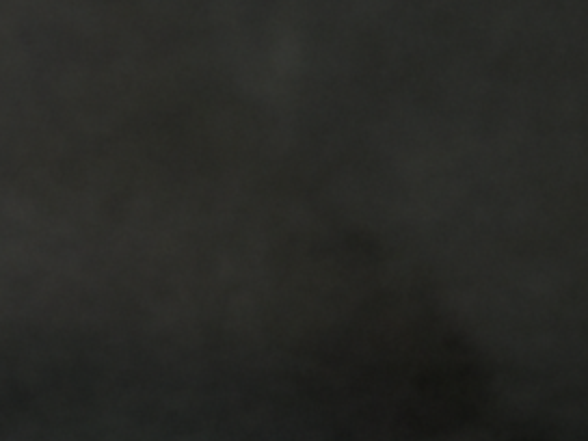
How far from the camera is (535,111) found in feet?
0.25

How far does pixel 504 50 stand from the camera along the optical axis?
73 millimetres

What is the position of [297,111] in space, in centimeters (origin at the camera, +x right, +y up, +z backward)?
(0.0, 0.9, -7.4)

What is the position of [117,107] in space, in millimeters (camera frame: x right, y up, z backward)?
(-15, 10, -72)

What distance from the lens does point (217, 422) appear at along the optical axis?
9.0 cm

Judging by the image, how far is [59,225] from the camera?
0.08m

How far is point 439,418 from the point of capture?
92 mm

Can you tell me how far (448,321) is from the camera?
0.09 metres

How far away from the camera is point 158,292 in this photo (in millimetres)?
82

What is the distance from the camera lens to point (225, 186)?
77 millimetres

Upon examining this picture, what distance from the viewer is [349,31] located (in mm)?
71
